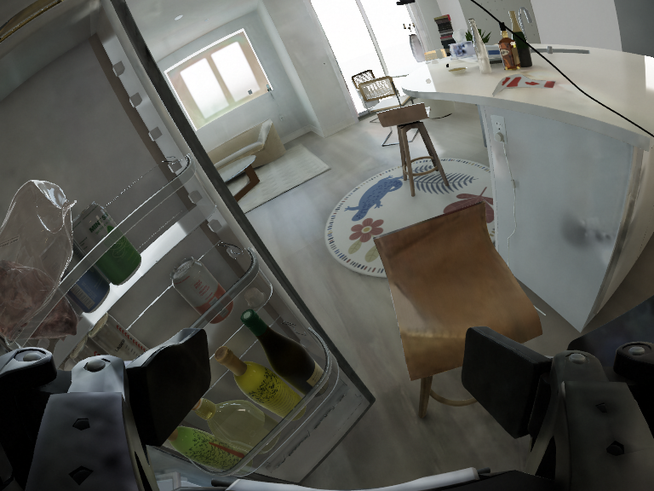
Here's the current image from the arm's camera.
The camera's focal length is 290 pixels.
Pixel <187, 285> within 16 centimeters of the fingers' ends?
no
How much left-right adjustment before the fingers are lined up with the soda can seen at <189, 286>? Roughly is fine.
left by 23 centimeters
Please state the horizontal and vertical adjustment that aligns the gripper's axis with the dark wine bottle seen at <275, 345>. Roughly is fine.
left by 9 centimeters, down by 13 centimeters
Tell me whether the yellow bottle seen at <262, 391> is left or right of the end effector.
left
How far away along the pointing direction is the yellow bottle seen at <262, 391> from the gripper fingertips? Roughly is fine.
36 centimeters
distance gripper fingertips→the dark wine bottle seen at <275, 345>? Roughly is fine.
41 centimeters
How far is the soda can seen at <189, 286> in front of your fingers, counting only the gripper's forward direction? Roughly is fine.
33 centimeters
